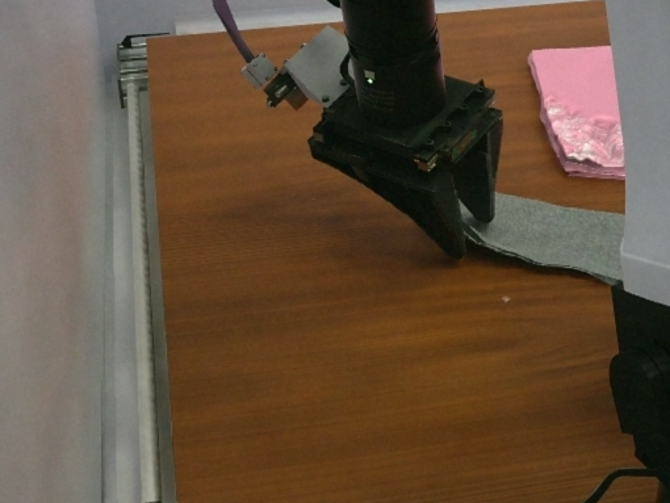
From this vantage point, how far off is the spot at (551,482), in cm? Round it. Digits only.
69
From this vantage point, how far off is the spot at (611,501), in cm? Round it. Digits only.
67
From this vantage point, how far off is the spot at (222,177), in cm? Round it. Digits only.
98
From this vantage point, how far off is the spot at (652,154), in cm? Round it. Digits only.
52
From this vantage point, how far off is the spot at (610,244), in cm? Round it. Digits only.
87
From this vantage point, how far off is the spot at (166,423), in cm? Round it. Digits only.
78
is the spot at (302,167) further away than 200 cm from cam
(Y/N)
N
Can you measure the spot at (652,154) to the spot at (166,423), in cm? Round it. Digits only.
38
